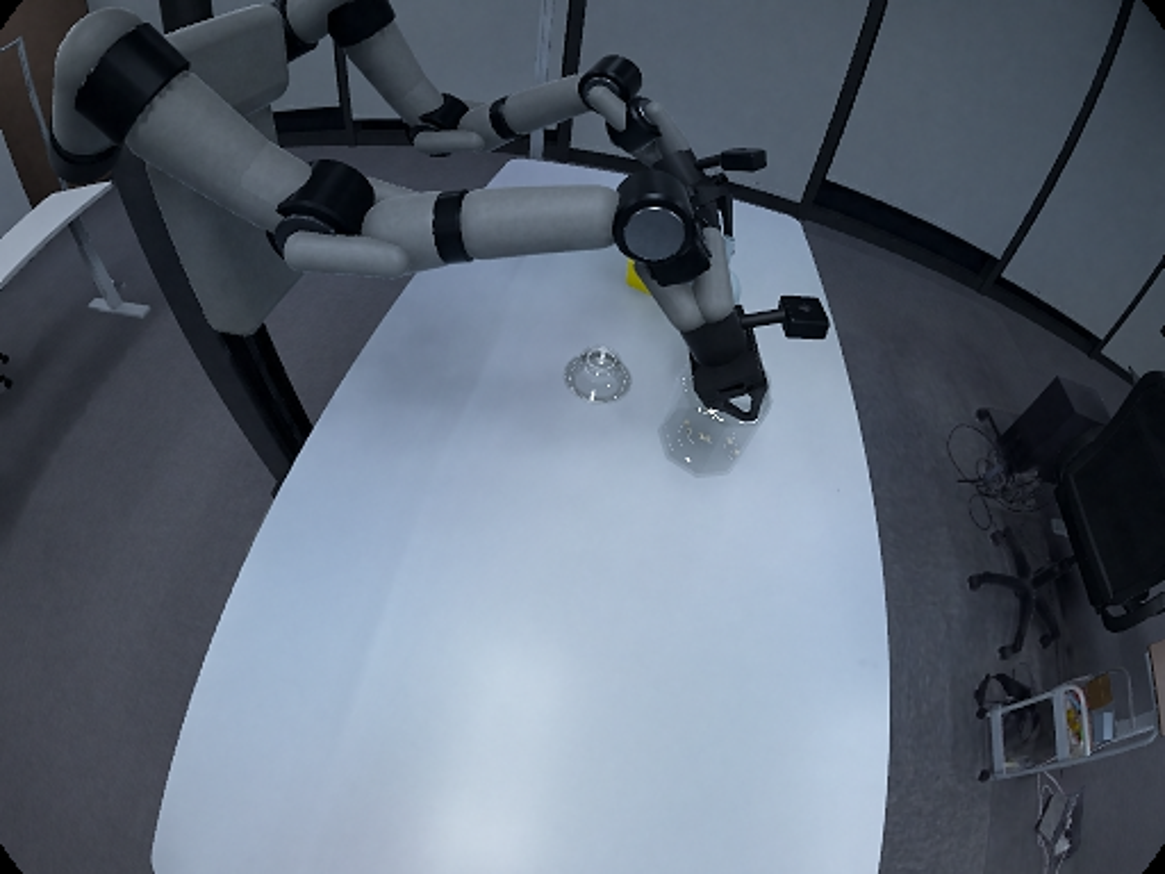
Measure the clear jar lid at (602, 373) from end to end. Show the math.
True size ≈ 8.2 cm
Endpoints: (573, 395), (623, 359)
Apparent size = √((623 − 573)² + (395 − 359)²) = 62 px
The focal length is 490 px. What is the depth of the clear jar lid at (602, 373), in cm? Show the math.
Depth = focal length × true size / apparent size = 490 × 8.2 / 62 = 64.8 cm
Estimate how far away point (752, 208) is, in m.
1.143
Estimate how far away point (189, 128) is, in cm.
22.7
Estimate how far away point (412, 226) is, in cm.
34.8
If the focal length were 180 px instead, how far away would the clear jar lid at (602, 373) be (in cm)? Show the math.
Depth = focal length × true size / apparent size = 180 × 8.2 / 62 = 23.8 cm
